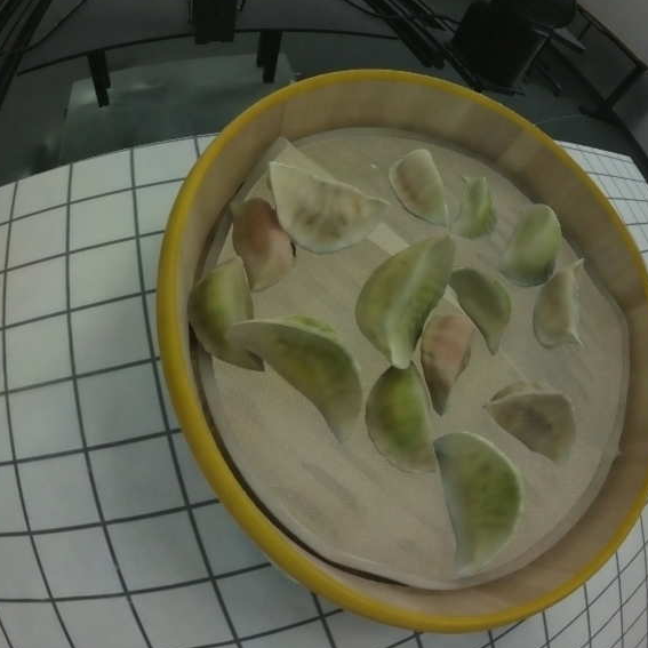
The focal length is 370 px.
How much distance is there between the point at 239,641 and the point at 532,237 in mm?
263

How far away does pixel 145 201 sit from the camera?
21.3 cm

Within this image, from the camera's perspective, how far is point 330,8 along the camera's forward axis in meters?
0.396

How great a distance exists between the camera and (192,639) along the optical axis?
13.6 centimetres

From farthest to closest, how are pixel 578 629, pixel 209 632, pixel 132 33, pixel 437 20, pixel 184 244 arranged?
pixel 437 20, pixel 132 33, pixel 578 629, pixel 209 632, pixel 184 244

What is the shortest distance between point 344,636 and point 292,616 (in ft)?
0.106

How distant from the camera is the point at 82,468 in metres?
0.154

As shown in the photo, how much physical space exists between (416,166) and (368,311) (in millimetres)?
87

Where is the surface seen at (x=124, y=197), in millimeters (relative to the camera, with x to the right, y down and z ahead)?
(-130, -83, 210)

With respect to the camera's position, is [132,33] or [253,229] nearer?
[253,229]

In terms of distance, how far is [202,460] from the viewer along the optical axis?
8.8cm

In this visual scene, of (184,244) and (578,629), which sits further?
(578,629)

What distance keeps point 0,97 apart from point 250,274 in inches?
14.92

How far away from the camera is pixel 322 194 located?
5.91 inches

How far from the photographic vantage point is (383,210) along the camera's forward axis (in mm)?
161

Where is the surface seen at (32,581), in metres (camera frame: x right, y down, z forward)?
(-0.155, 0.138, 0.122)

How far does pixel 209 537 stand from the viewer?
159 mm
